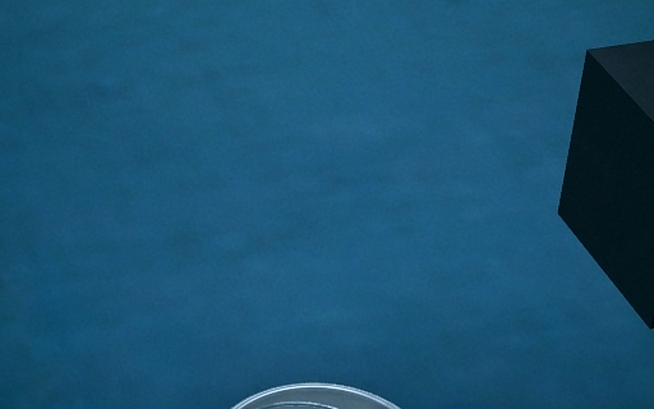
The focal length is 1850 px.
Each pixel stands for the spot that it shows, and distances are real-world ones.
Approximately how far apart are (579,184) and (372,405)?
191 millimetres

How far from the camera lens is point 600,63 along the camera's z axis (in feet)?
0.745

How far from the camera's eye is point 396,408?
16.42 inches

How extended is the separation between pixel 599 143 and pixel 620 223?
0.034 feet

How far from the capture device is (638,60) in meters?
0.228

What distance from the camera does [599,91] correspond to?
22.8cm

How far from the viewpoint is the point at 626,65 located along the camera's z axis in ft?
0.744

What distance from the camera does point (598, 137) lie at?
230 millimetres

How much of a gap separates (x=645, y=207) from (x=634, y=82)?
15 millimetres

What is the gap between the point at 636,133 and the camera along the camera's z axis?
22.1 centimetres

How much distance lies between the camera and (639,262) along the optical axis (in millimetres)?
225

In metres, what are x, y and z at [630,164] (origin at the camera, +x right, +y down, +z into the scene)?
(0.037, -0.005, 0.224)

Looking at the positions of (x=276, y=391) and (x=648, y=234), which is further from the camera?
(x=276, y=391)

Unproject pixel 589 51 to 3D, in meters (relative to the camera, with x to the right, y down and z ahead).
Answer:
(0.032, -0.019, 0.229)

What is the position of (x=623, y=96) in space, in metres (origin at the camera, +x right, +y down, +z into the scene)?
(0.036, -0.013, 0.222)

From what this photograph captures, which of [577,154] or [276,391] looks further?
[276,391]

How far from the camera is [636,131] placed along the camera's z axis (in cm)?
22.1
